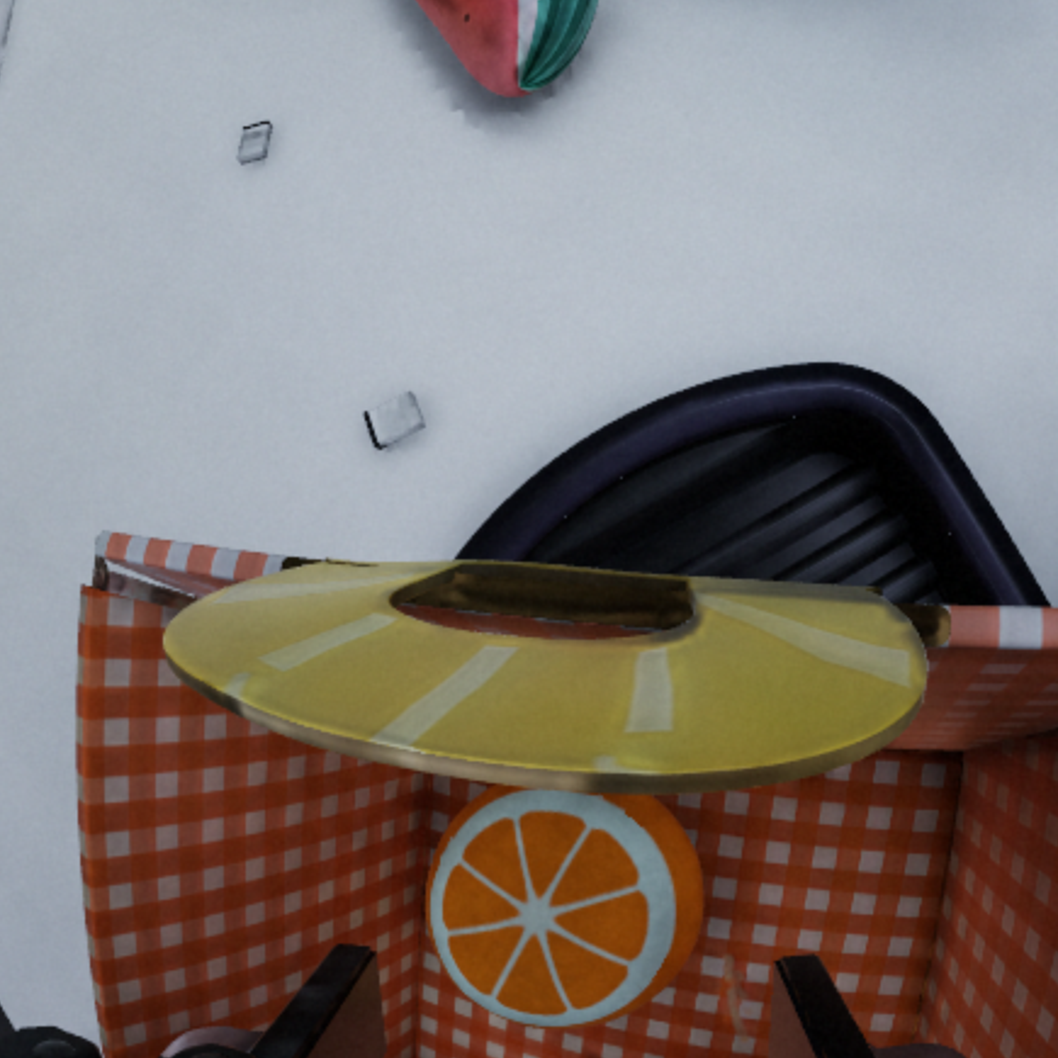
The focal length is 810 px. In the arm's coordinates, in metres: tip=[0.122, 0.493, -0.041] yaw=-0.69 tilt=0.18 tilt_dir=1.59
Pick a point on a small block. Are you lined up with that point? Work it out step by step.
Small block: pixel (380, 419)
Going straight down, the gripper lands at: (595, 955)
Error right in the image: about -0.080 m
Error up in the image: about 0.135 m
Image right, in the arm's axes = (cos(yaw), sin(yaw)) = (cos(-0.69), sin(-0.69)) = (0.771, -0.637)
Image up, in the arm's axes = (-sin(yaw), cos(yaw)) = (0.637, 0.771)
Move = error right * image right + error up * image up = -0.080 * (0.771, -0.637) + 0.135 * (0.637, 0.771) = (0.024, 0.155) m
Goal = tip + move = (0.122, 0.493) + (0.024, 0.155) = (0.146, 0.648) m
Distance to move = sqrt(0.024^2 + 0.155^2) = 0.157 m
Lined up (within 0.02 m)? 0.157 >= 0.02, so no
